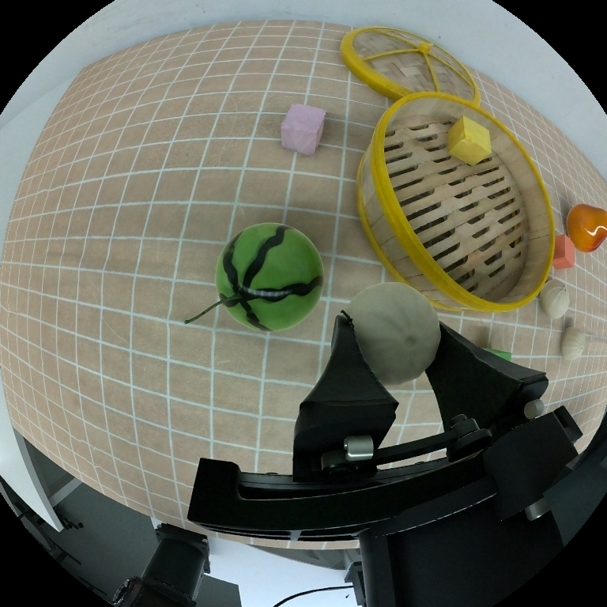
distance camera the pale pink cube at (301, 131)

18.0 centimetres, roughly.

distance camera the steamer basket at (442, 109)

17.4 centimetres, roughly.

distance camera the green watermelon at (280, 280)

13.6 centimetres, roughly.

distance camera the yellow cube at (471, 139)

15.7 centimetres, roughly.

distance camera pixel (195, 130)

20.9 centimetres, roughly.

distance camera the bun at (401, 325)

9.3 centimetres, roughly.

